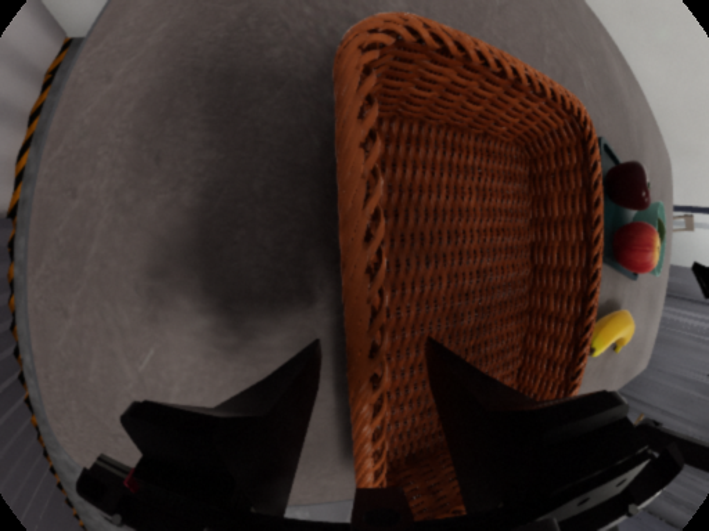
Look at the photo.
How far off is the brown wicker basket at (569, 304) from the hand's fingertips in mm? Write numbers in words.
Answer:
one hundred sixty-seven millimetres
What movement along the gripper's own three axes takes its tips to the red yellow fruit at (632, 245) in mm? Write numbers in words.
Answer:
three hundred thirty-two millimetres to the right, twenty millimetres up, one hundred forty-six millimetres forward
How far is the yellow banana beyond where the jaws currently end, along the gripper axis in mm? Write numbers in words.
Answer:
one hundred thirty-two millimetres
